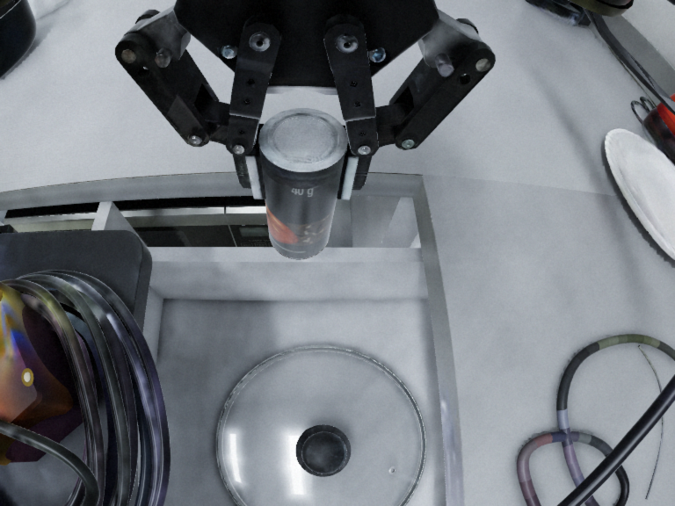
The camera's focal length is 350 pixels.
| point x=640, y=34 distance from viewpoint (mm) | 462 |
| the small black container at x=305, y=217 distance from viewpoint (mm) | 174 |
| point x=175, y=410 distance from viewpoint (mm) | 362 |
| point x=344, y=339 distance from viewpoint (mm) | 424 |
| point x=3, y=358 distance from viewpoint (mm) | 111 |
